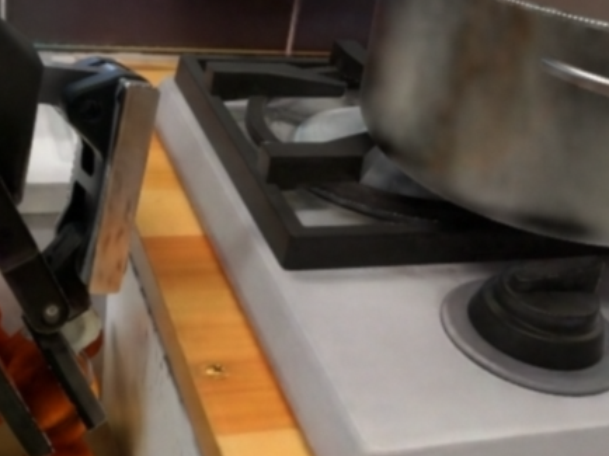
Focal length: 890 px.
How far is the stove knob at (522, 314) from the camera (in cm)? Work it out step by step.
True span: about 3.3 cm
Edges: (468, 316), (601, 313)
Apparent span = sqrt((601 - 468)^2 + (316 - 313)^2) = 133 px
Distance = focal length * true span / apparent span = 890 * 3.3 / 133 = 22.1 cm
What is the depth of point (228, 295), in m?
0.264
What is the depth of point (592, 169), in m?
0.223
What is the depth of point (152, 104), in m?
0.231
